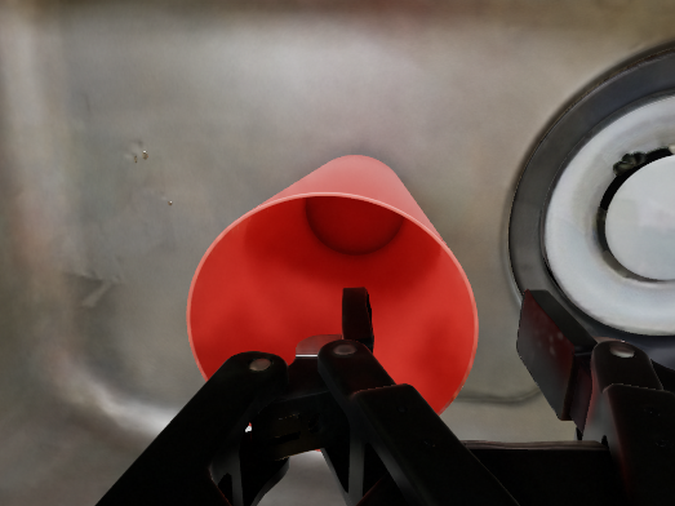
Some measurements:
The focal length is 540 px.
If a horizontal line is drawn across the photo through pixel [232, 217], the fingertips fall below it.
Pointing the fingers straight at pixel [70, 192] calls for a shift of 0.191 meters left and 0.002 meters up.
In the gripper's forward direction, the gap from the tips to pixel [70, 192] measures 0.167 meters.
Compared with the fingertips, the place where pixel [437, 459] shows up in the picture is lower.
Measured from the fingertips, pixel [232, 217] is 0.183 meters away.
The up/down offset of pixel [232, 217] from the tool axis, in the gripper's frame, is 0.011 meters down.
